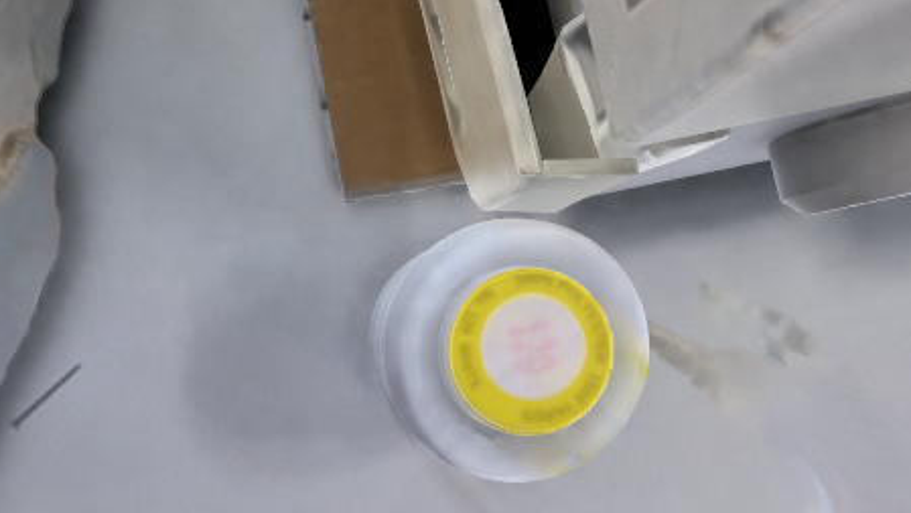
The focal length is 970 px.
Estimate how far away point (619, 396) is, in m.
0.165
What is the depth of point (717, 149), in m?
0.207
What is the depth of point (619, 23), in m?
0.153
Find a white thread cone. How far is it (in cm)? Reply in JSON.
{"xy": [556, 361], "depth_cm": 15.6}
